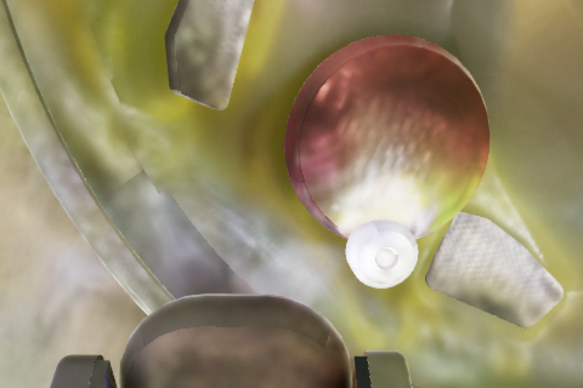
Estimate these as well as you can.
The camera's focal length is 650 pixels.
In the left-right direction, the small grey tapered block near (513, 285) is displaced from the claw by 7 centimeters to the right.
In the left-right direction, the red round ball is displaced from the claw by 3 centimeters to the right.
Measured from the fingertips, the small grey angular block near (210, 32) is 8 centimeters away.
